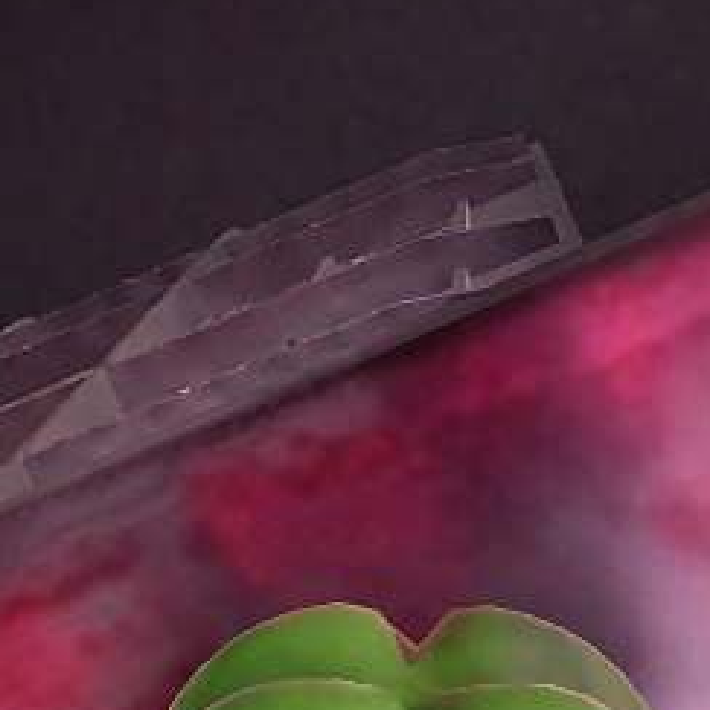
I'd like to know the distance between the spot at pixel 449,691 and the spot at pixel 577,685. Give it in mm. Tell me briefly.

Approximately 15 millimetres.

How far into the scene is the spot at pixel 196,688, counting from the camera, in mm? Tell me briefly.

Roughly 167 millimetres.

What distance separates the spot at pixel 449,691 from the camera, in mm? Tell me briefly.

I'd estimate 155 millimetres.

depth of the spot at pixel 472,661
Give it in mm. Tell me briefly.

That's 162 millimetres.

